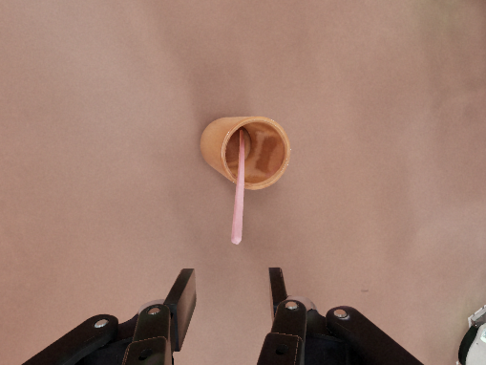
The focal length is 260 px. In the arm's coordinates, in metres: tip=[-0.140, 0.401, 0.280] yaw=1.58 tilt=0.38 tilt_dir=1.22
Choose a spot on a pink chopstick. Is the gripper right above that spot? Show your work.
Pink chopstick: pixel (241, 170)
Spot straight below the gripper: (184, 184)
Gap right in the picture: about 0.050 m
Gap up in the picture: about 0.039 m
Picture right, in the arm's axes = (cos(yaw), sin(yaw)) = (cos(1.58), sin(1.58)) = (-0.009, 1.000)
Picture up, in the arm's axes = (-sin(yaw), cos(yaw)) = (-1.000, -0.009)
Move = gap right * picture right + gap up * picture up = 0.050 * (-0.009, 1.000) + 0.039 * (-1.000, -0.009) = (-0.039, 0.050) m
Goal = tip + move = (-0.140, 0.401) + (-0.039, 0.050) = (-0.179, 0.451) m
Length of the move = sqrt((-0.039)^2 + 0.050^2) = 0.063 m
Lined up (within 0.02 m)? 0.063 >= 0.02, so no
